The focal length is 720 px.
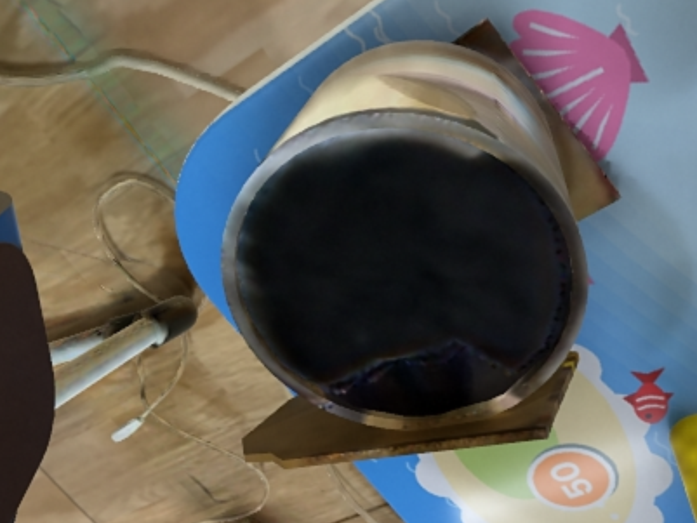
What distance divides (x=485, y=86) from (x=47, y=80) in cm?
41.9

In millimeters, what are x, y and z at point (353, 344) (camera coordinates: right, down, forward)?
(1, 12, 110)

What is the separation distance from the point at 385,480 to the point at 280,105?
0.099 meters

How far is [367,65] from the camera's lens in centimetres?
11.6

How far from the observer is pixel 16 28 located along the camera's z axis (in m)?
0.450

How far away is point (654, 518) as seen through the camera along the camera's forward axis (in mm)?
177

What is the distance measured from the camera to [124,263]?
0.528 meters

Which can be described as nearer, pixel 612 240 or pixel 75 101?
pixel 612 240

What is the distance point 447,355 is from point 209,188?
0.069m

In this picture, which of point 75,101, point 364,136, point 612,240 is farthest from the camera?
point 75,101

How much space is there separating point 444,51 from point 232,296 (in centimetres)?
5.4

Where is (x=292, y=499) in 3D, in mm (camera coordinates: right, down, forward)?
(-46, 195, 619)

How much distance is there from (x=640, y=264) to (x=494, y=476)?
0.216 feet

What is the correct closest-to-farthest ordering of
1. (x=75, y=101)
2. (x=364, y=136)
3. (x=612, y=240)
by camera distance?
1. (x=364, y=136)
2. (x=612, y=240)
3. (x=75, y=101)

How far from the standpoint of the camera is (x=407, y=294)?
0.105 metres

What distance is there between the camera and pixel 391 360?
111 millimetres

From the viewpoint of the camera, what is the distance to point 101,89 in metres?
0.462

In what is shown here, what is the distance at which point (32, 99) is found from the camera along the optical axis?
47.4 cm

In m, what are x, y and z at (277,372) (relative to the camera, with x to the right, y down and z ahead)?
(-0.011, 0.017, 0.113)

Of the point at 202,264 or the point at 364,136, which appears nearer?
the point at 364,136

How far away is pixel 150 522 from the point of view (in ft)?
2.172

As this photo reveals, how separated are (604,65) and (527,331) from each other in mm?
55
